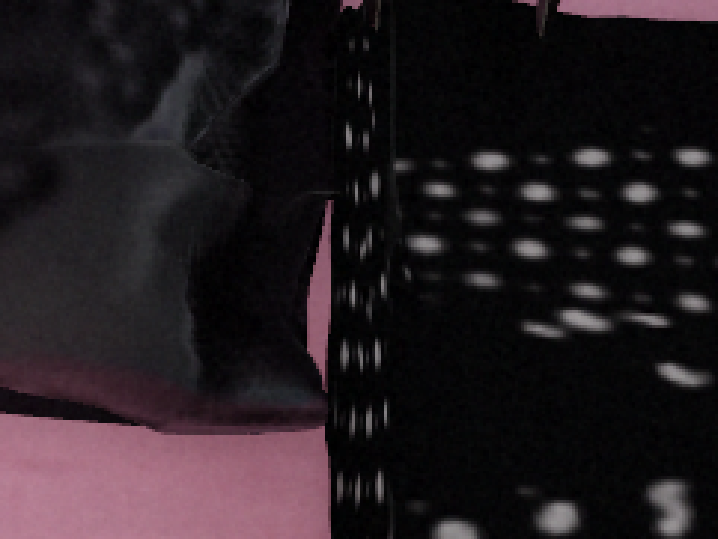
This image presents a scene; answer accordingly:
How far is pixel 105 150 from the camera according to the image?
269 mm

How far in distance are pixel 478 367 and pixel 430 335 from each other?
1.3cm

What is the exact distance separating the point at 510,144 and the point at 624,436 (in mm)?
78

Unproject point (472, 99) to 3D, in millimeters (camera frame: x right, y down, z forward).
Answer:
(28, -41, 309)

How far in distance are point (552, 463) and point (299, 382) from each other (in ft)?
0.186

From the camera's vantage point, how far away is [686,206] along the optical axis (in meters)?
0.296

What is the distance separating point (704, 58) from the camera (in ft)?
1.040

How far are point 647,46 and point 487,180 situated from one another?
0.058 m

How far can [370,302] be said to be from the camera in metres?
0.278

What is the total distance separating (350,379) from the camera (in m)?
0.270

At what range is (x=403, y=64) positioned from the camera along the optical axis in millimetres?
312

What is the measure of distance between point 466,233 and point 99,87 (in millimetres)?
89

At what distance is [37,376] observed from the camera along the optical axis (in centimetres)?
24.4

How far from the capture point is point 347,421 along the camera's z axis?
0.265 meters

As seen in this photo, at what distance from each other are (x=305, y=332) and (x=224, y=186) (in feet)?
0.122

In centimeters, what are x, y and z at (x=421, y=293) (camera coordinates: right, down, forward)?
(1.4, 0.6, 28.3)

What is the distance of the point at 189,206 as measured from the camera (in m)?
0.274

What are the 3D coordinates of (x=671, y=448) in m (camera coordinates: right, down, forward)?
(0.067, 0.039, 0.266)
